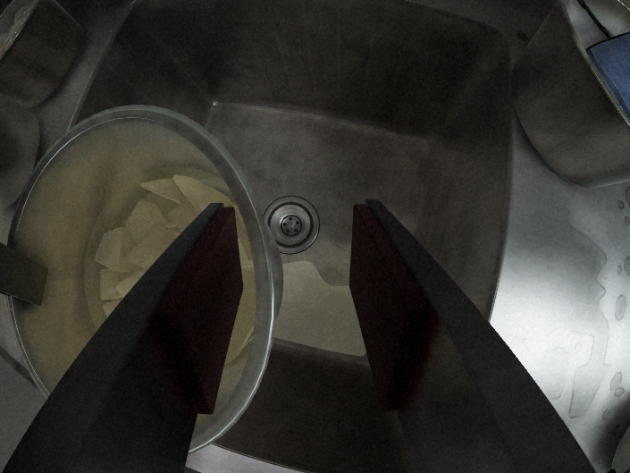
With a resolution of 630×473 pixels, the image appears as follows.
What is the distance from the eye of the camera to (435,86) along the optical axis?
0.429 m

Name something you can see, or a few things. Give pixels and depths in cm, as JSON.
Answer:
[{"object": "pale yellow chunk", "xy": [113, 249], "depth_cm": 18.0}, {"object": "drain strainer", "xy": [289, 231], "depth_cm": 63.7}]

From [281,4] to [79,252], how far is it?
14.51 inches

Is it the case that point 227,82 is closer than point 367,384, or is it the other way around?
point 367,384

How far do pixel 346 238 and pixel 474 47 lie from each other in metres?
0.411

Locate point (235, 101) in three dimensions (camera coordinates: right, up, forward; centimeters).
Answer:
(-17.8, 30.6, 64.4)

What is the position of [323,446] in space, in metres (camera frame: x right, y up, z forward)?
(0.011, -0.230, 0.288)

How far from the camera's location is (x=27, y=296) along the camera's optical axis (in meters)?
0.125

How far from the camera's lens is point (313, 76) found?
1.622 feet

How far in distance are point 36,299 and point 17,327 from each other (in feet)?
0.074

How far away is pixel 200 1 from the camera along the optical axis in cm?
32.8

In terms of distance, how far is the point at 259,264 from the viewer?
0.370 ft

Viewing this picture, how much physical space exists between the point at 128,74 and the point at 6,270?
1.274 ft

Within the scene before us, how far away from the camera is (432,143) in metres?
0.600

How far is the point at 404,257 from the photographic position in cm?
4.7

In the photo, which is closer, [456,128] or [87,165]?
[87,165]

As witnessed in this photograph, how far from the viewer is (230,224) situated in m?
0.068

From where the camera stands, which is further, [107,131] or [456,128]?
[456,128]
